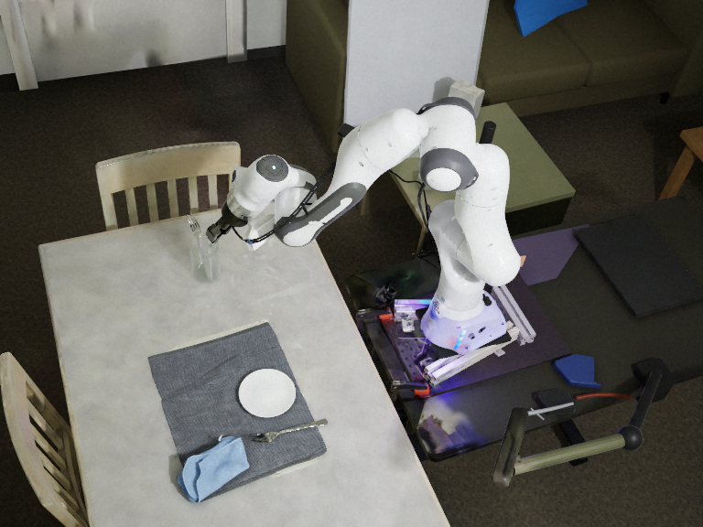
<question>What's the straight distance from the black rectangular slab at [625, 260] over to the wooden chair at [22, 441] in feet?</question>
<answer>5.6</answer>
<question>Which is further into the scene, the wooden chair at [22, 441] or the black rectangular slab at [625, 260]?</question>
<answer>black rectangular slab</answer>
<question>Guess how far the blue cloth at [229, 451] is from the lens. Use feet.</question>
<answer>6.3</answer>
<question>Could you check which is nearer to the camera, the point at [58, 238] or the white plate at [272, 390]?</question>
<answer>white plate at [272, 390]</answer>
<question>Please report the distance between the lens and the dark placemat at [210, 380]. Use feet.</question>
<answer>6.8</answer>
